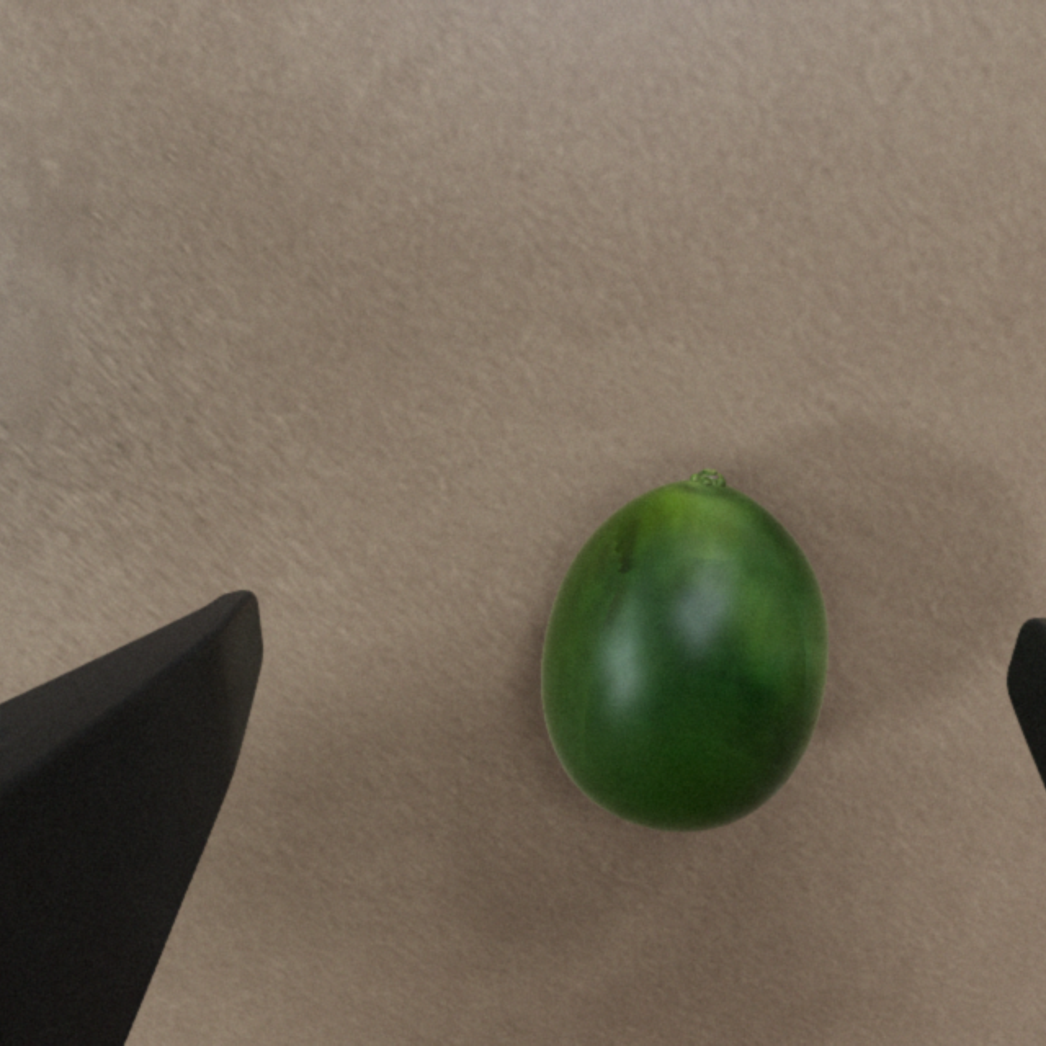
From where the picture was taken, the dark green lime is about 180 mm away.
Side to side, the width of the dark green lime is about 59 mm.
